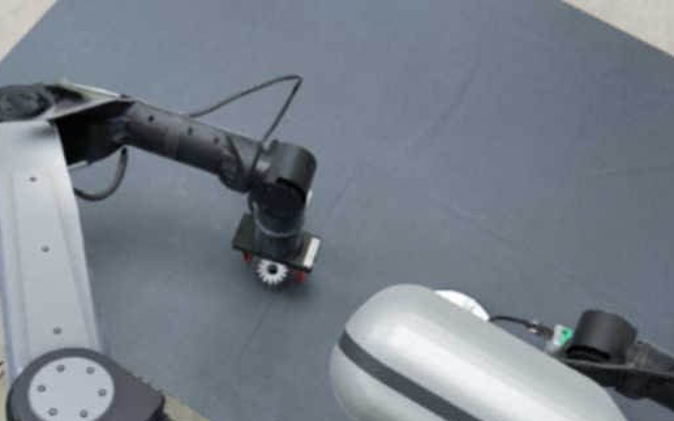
The additional distance from the camera to point 562,89, beyond the metal gear near 262,275, is 18.1 cm.
The scene depth at point 63,376 is 57.1 cm.
In the real scene, point 423,86 and point 419,200 are separated by 19.8 cm, point to point.
